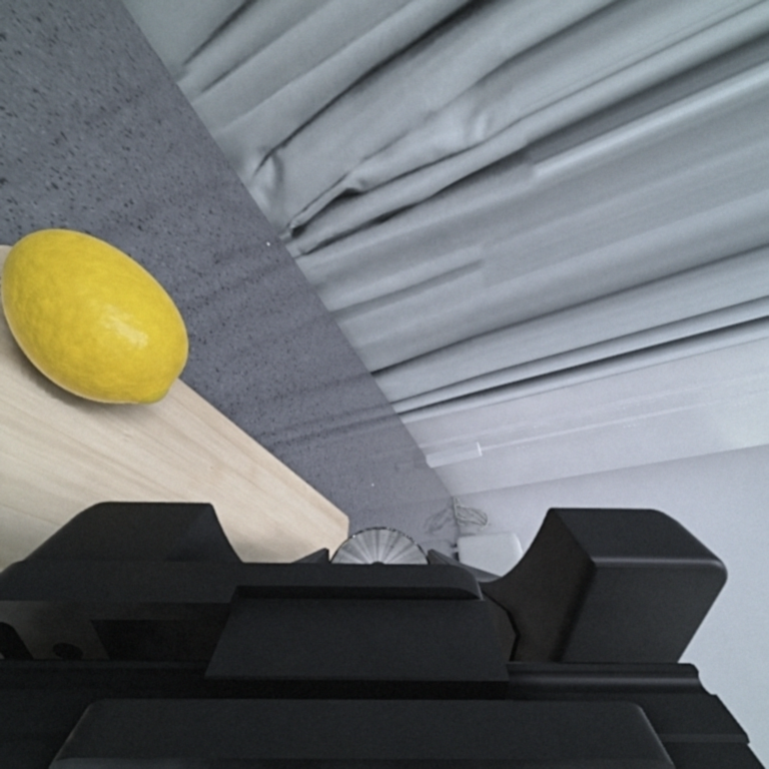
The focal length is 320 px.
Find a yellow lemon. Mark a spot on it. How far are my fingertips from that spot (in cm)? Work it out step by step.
Where the fingertips would meet: at (376, 556), depth ≈ 14.9 cm
Yellow lemon: at (53, 275), depth ≈ 13.6 cm
Forward = object depth - fingertip depth = 13.6 - 14.9 = -1.3 cm
Right of the fingertips ≈ -13.7 cm
Down from the fingertips ≈ -12.7 cm
Straight-line distance = sqrt(forward^2 + right^2 + down^2) = sqrt((-1.3)^2 + (-13.7)^2 + (-12.7)^2) = 18.7 cm
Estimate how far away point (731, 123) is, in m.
0.392
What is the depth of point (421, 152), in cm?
40.5
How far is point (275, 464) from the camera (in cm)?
30.8
